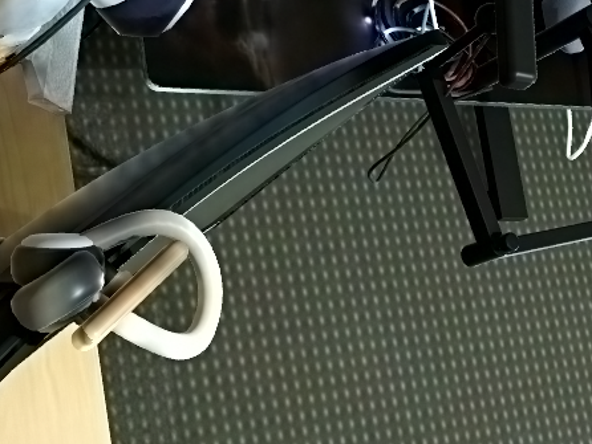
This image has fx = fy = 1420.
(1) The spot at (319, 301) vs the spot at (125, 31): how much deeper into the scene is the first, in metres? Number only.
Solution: 1.3
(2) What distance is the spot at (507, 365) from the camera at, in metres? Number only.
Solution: 2.7
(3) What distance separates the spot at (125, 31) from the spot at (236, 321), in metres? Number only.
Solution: 1.2
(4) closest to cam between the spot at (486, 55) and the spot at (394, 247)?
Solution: spot at (486, 55)
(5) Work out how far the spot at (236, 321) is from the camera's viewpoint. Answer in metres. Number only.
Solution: 2.5
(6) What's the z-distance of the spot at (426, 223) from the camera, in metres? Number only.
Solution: 2.7
